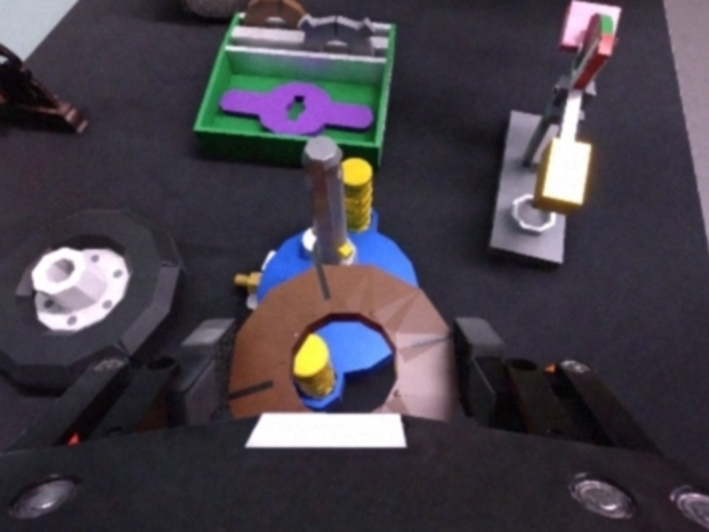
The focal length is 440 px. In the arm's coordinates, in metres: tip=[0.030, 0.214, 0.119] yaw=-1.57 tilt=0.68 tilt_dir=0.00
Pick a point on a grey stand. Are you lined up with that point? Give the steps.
Grey stand: pixel (543, 205)
Where the gripper would land if it went straight down: (354, 429)
Offset right in the picture: about 0.110 m
Offset up in the picture: about 0.113 m
Picture right, in the arm's axes = (cos(yaw), sin(yaw)) = (cos(-1.57), sin(-1.57)) = (0.001, -1.000)
Picture up, in the arm's axes = (-sin(yaw), cos(yaw)) = (1.000, 0.001)
Move = offset right * picture right + offset up * picture up = 0.110 * (0.001, -1.000) + 0.113 * (1.000, 0.001) = (0.113, -0.110) m
Target = tip + move = (0.030, 0.214) + (0.113, -0.110) = (0.143, 0.104) m
Length of the move = sqrt(0.113^2 + (-0.110)^2) = 0.158 m
Lined up (within 0.02 m)? 0.158 >= 0.02, so no
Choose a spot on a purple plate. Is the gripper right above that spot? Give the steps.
Purple plate: pixel (321, 109)
Where the gripper would land if it went straight down: (354, 429)
Offset right in the picture: about -0.027 m
Offset up in the picture: about 0.233 m
Picture right, in the arm's axes = (cos(yaw), sin(yaw)) = (cos(-1.57), sin(-1.57)) = (0.001, -1.000)
Picture up, in the arm's axes = (-sin(yaw), cos(yaw)) = (1.000, 0.001)
Move = offset right * picture right + offset up * picture up = -0.027 * (0.001, -1.000) + 0.233 * (1.000, 0.001) = (0.233, 0.027) m
Target = tip + move = (0.030, 0.214) + (0.233, 0.027) = (0.263, 0.241) m
Length of the move = sqrt(0.233^2 + 0.027^2) = 0.235 m
Lined up (within 0.02 m)? 0.235 >= 0.02, so no
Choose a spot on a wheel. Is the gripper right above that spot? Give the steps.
Wheel: pixel (45, 299)
Where the gripper would land if it went straight down: (354, 429)
Offset right in the picture: about -0.191 m
Offset up in the picture: about 0.073 m
Picture right, in the arm's axes = (cos(yaw), sin(yaw)) = (cos(-1.57), sin(-1.57)) = (0.001, -1.000)
Picture up, in the arm's axes = (-sin(yaw), cos(yaw)) = (1.000, 0.001)
Move = offset right * picture right + offset up * picture up = -0.191 * (0.001, -1.000) + 0.073 * (1.000, 0.001) = (0.073, 0.191) m
Target = tip + move = (0.030, 0.214) + (0.073, 0.191) = (0.103, 0.405) m
Length of the move = sqrt(0.073^2 + 0.191^2) = 0.204 m
Lined up (within 0.02 m)? 0.204 >= 0.02, so no
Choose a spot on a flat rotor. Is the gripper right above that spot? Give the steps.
Flat rotor: pixel (363, 32)
Where the gripper would land if it went straight down: (354, 429)
Offset right in the picture: about 0.007 m
Offset up in the picture: about 0.278 m
Picture right, in the arm's axes = (cos(yaw), sin(yaw)) = (cos(-1.57), sin(-1.57)) = (0.001, -1.000)
Picture up, in the arm's axes = (-sin(yaw), cos(yaw)) = (1.000, 0.001)
Move = offset right * picture right + offset up * picture up = 0.007 * (0.001, -1.000) + 0.278 * (1.000, 0.001) = (0.278, -0.007) m
Target = tip + move = (0.030, 0.214) + (0.278, -0.007) = (0.308, 0.207) m
Length of the move = sqrt(0.278^2 + (-0.007)^2) = 0.278 m
Lined up (within 0.02 m)? 0.278 >= 0.02, so no
